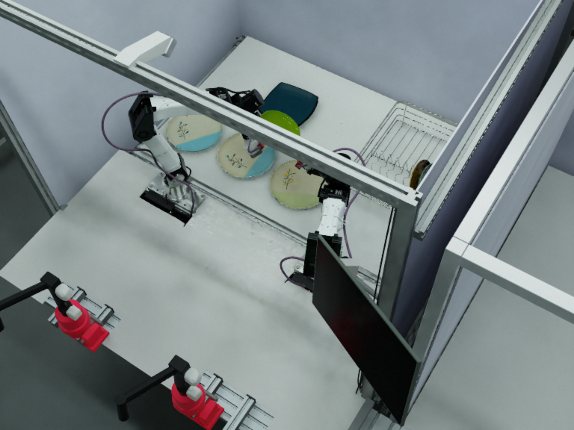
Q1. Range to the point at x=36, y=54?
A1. 6.4 feet

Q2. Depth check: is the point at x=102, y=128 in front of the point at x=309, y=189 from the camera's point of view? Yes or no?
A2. Yes

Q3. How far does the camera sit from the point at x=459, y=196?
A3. 5.7 feet

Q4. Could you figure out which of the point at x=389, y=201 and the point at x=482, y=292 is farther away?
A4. The point at x=482, y=292

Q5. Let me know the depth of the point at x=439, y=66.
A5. 7.8 feet

